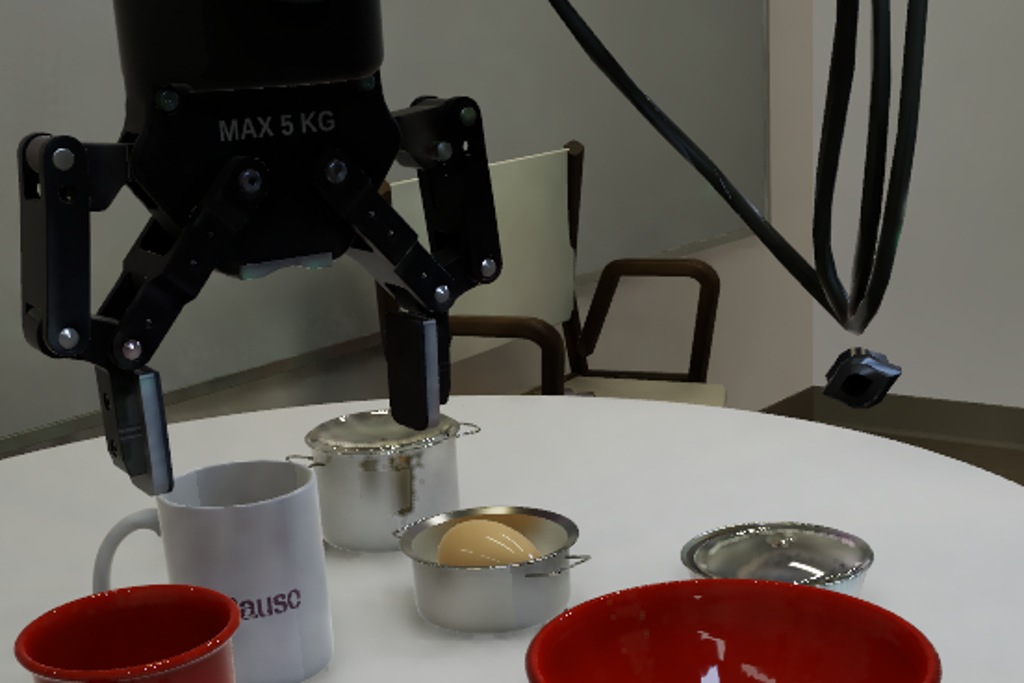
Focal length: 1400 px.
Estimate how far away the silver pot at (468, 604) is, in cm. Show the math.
Actual span ≈ 8.6 cm
Edge pixels: (413, 588), (569, 550)
Span in the image = √((569 - 413)² + (588 - 550)²) = 161 px
Distance from the camera = focal length × actual span / span in the image = 1400 × 8.6 / 161 = 74.8 cm
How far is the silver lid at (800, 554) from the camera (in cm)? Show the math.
Actual span ≈ 9.1 cm
Edge pixels: (696, 554), (871, 554)
Span in the image = 871 - 696 = 175 px
Distance from the camera = focal length × actual span / span in the image = 1400 × 9.1 / 175 = 72.8 cm
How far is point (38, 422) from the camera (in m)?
1.931
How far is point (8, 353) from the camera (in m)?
1.882
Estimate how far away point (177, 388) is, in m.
2.096
